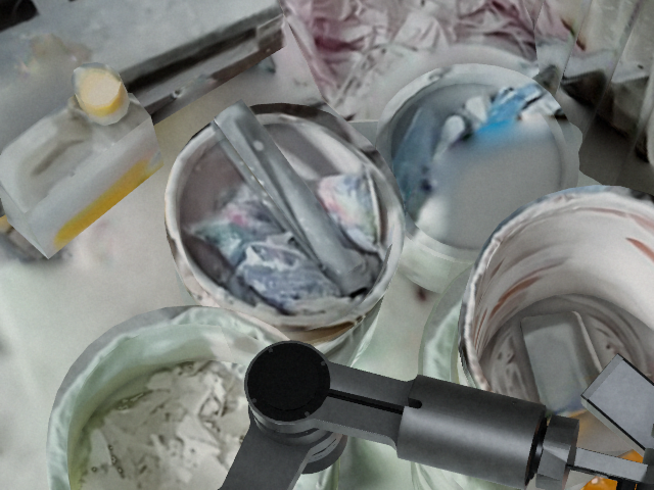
- If you measured straight from the point at (240, 211) to the white jerrycan located at (48, 210) with a ruler, what would you get? (in feet)
- around 0.7 ft
- If you measured straight from the point at (438, 276) to the point at (172, 487) with a ruler, what would you get? (in feet)
- around 1.8 ft
- If you measured straight from the point at (147, 20) to the point at (489, 474) with a ruler, what would you get? (in feet)
- around 4.0 ft
- If you measured straight from the point at (459, 245) to the point at (307, 469) with a ruler, what would you get? (in feet)
- around 3.2 ft
- Need the closer of the point at (307, 469) and the point at (438, 276) to the camera.
- the point at (307, 469)
- The white jerrycan located at (48, 210) is how far from the camera? (in feet)
- around 8.1 ft
- what is distance of the point at (172, 487) to the camera
(in feet)
- around 7.4 ft
